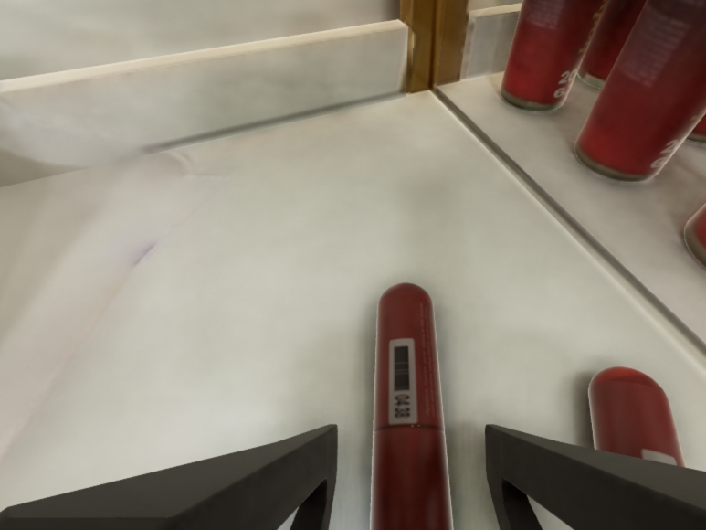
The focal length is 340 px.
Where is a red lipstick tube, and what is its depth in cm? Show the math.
Position in the image: (398, 428)
Opposite edges: (373, 424), (443, 424)
Size in pixels = 443 − 373 = 70 px
Real size ≈ 2.1 cm
Distance from the camera = focal length × real size / size in pixels = 340 × 2.1 / 70 = 10.2 cm
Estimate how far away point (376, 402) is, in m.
0.103
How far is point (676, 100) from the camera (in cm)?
15.3
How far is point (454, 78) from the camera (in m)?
0.269
